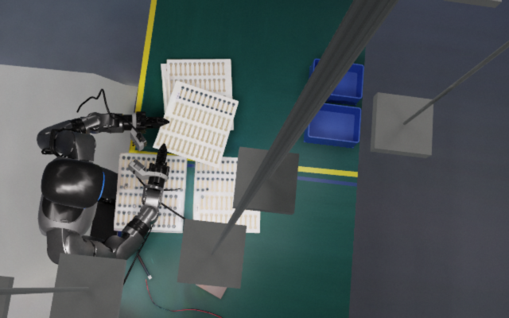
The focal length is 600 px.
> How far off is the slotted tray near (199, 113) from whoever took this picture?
1.91 metres
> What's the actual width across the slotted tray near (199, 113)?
0.21 metres
